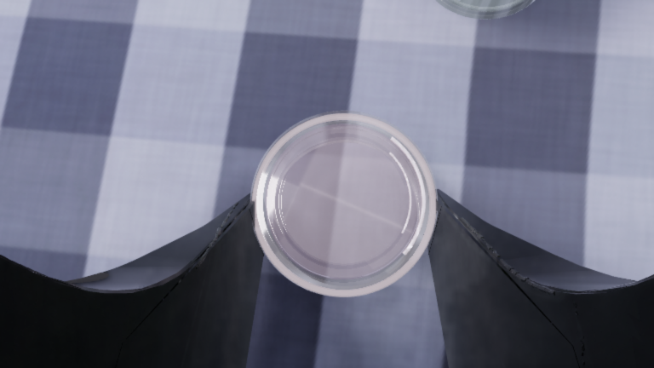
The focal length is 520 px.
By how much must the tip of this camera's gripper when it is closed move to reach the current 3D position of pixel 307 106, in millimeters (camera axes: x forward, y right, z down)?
(26, -11, -26)

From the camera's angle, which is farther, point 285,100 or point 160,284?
point 285,100

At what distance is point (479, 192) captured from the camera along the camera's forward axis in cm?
16.5

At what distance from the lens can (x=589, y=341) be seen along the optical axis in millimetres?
57

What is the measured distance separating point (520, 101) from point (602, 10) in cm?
4.2

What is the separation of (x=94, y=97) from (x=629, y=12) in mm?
182

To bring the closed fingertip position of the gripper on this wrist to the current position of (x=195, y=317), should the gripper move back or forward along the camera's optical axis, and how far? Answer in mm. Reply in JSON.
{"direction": "back", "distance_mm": 55}

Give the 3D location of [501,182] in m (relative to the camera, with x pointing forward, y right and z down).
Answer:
(0.165, 0.056, 0.000)

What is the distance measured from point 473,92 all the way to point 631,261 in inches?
2.80

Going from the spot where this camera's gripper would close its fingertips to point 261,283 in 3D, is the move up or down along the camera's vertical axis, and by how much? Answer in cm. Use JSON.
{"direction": "down", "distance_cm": 3.1}

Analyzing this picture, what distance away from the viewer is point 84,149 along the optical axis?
0.17 m

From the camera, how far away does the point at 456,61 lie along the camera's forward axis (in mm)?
172

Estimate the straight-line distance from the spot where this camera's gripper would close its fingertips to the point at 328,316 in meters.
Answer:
0.04

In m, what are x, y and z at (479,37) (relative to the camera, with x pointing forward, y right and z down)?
(0.173, 0.051, -0.049)

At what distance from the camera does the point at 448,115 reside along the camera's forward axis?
0.17m

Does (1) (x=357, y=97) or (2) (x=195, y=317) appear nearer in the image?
(2) (x=195, y=317)

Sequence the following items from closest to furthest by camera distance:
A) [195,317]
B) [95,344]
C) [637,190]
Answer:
[95,344] → [195,317] → [637,190]

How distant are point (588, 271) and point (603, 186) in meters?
0.09

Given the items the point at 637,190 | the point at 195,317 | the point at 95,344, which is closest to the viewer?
the point at 95,344

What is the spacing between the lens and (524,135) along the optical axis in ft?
0.55

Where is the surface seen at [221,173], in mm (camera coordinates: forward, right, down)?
(171, -35, -4)

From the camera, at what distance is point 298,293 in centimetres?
16.3

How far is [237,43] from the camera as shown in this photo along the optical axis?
17.8 centimetres

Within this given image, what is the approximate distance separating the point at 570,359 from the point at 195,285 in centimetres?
6.0

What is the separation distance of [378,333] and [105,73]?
126 millimetres

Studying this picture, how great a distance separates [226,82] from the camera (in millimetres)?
176

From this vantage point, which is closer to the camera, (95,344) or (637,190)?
(95,344)
